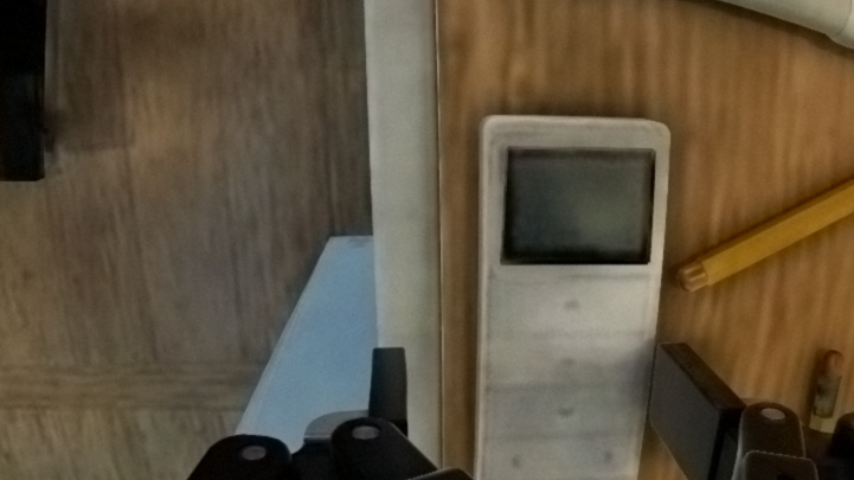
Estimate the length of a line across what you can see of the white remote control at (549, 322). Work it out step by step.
Physical size ≈ 4.4 cm
Opposite edges: (477, 321), (656, 325)
Apparent size = √((656 − 477)² + (325 − 321)²) = 179 px
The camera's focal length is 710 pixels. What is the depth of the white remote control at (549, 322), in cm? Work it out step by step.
Distance from the camera = focal length × physical size ÷ apparent size = 710 × 4.4 ÷ 179 = 17.5 cm
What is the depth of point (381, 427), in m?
0.118
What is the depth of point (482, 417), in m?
0.173
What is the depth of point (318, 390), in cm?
48.7
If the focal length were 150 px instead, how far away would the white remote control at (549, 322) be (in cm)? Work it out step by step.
Distance from the camera = focal length × physical size ÷ apparent size = 150 × 4.4 ÷ 179 = 3.7 cm
